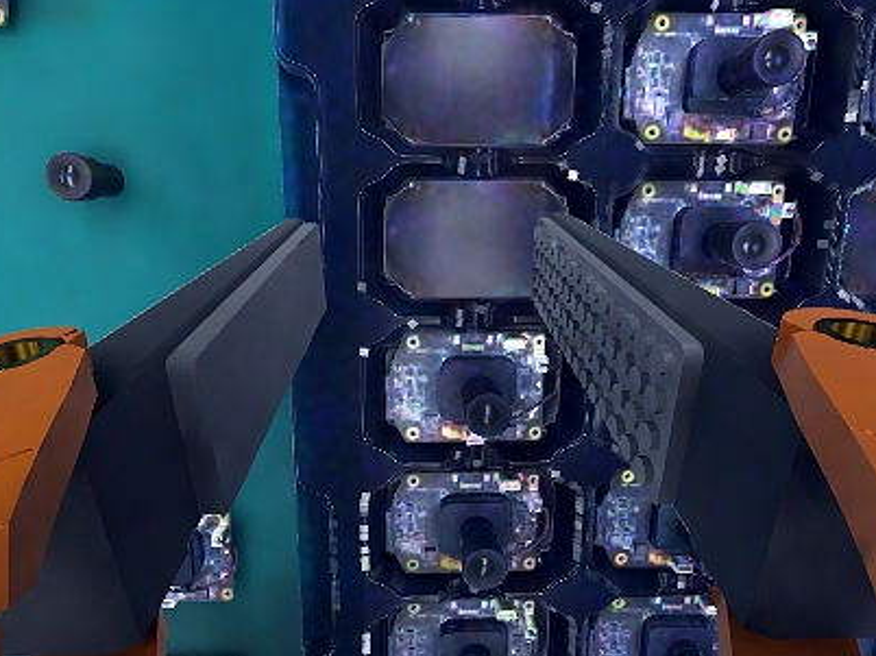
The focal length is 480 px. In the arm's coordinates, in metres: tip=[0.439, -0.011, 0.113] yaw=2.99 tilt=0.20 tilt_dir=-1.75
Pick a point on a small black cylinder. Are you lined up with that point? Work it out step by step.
Small black cylinder: at (81, 177)
Going straight down, the gripper lands at: (424, 245)
Offset right in the picture: about -0.103 m
Offset up in the picture: about 0.025 m
Picture right, in the arm's axes = (cos(yaw), sin(yaw)) = (cos(2.99), sin(2.99)) = (-0.989, 0.151)
Picture up, in the arm's axes = (-sin(yaw), cos(yaw)) = (-0.151, -0.989)
Move = offset right * picture right + offset up * picture up = -0.103 * (-0.989, 0.151) + 0.025 * (-0.151, -0.989) = (0.098, -0.040) m
Goal = tip + move = (0.439, -0.011) + (0.098, -0.040) = (0.537, -0.051) m
Length of the move = sqrt(0.098^2 + (-0.040)^2) = 0.106 m
Lined up (within 0.02 m)? 0.106 >= 0.02, so no
